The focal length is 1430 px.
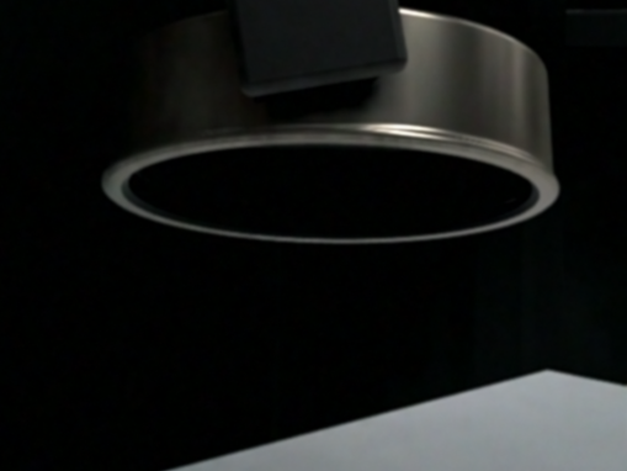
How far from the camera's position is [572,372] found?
1.580 m

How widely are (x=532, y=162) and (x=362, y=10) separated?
38 millimetres

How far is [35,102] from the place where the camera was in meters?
1.244

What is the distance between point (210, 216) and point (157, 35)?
0.051 m

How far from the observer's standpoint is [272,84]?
0.192 metres

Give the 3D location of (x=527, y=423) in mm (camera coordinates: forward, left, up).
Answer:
(581, -87, -77)

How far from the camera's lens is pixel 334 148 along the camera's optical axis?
0.264 metres

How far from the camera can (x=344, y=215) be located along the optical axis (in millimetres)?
266

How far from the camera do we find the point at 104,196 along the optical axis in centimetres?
130.0

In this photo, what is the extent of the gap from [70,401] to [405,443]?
2.648ft

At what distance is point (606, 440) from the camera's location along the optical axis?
1.823 ft

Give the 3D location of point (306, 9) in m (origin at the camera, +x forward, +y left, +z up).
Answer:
(0.193, 0.001, 0.031)

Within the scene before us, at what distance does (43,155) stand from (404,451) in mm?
780

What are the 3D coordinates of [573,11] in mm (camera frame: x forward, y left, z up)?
(1461, -267, 230)

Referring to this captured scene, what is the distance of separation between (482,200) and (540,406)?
1.218 ft

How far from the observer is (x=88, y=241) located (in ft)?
4.262

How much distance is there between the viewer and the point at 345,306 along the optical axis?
1611mm
